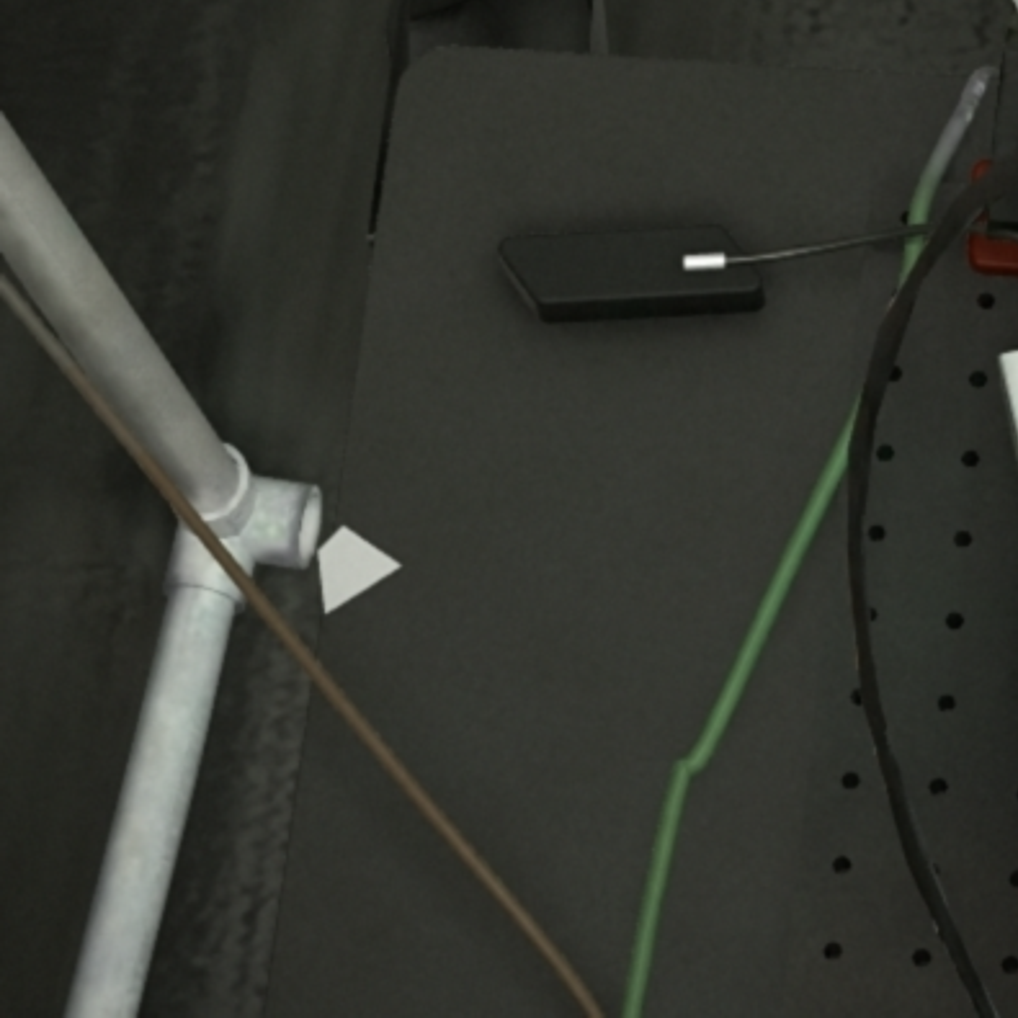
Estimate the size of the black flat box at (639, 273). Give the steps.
Real size ≈ 7.4 cm
Endpoints: (510, 280), (755, 267)
Size in pixels = √((755 - 510)² + (280 - 267)²) = 245 px
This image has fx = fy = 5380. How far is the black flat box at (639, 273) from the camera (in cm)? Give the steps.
Depth = focal length × real size / size in pixels = 5380 × 7.4 / 245 = 162.5 cm
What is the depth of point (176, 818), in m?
2.491
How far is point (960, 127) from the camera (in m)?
1.627
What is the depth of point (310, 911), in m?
1.554
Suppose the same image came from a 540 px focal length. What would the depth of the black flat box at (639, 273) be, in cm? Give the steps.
Depth = focal length × real size / size in pixels = 540 × 7.4 / 245 = 16.3 cm
